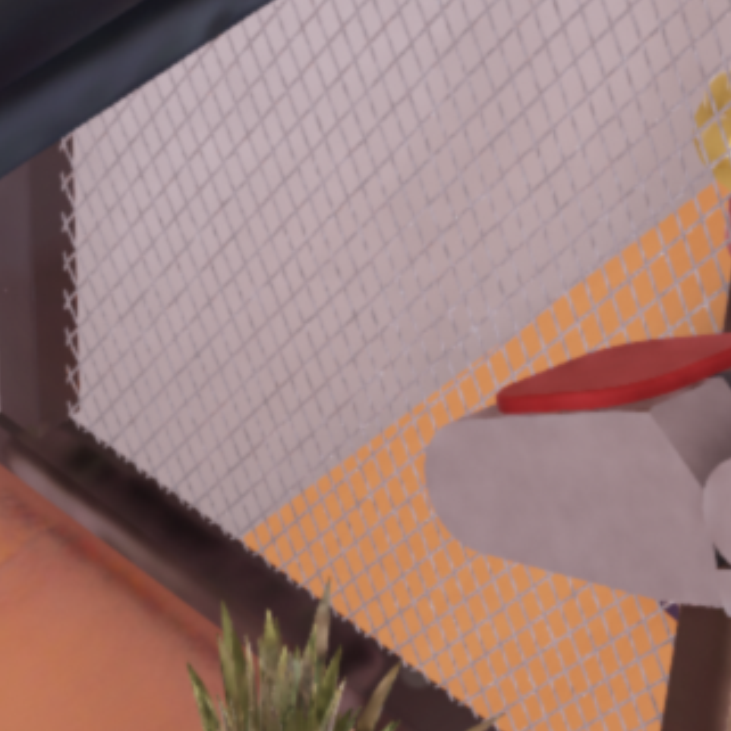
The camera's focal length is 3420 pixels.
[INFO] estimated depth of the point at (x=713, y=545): 0.441 m
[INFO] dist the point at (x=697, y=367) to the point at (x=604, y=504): 0.022 m
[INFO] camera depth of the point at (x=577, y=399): 0.453 m
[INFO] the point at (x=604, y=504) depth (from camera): 0.453 m
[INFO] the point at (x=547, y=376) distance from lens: 0.471 m
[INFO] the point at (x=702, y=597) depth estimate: 0.445 m
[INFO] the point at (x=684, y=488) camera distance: 0.442 m
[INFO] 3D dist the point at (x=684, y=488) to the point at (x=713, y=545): 0.008 m
